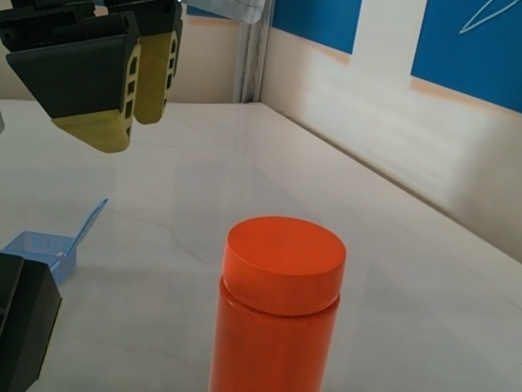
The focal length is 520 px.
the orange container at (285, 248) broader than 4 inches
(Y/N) N
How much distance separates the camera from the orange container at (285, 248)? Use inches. 8.4
